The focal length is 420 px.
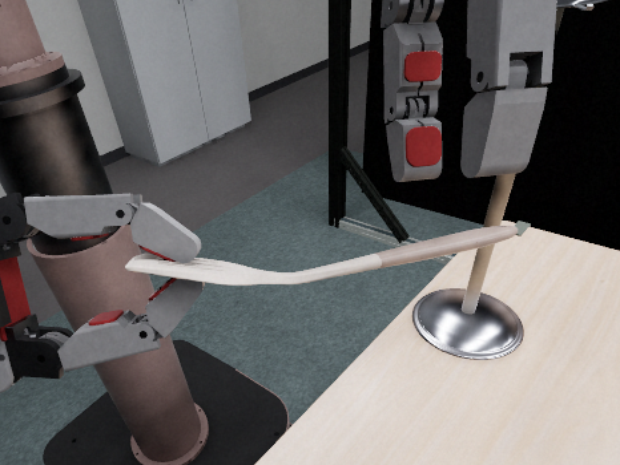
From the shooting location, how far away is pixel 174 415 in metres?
0.803

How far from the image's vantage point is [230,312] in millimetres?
1640

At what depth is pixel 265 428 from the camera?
94.8 centimetres

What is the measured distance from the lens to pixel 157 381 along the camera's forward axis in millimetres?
734

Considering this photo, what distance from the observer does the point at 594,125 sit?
1689mm

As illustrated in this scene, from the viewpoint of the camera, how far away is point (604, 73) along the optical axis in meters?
1.611

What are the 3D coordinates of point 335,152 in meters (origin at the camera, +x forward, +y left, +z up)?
(1.941, -0.088, 0.333)

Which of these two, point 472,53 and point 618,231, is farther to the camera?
point 618,231

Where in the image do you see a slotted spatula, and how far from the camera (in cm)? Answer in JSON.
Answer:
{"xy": [487, 238], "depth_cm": 35.1}

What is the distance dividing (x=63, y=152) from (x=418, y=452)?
1.836ft

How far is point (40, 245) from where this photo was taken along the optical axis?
0.548 metres

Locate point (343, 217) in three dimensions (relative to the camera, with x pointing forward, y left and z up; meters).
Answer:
(2.145, -0.141, 0.058)

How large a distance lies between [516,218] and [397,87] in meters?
1.821

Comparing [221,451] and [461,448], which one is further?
[221,451]

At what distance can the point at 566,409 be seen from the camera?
0.528 meters

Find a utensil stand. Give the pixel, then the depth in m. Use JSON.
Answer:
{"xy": [492, 320], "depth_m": 0.627}

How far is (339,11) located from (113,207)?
158.9cm

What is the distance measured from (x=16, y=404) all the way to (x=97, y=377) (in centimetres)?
28.9

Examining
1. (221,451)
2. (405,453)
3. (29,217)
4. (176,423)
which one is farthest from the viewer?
(221,451)
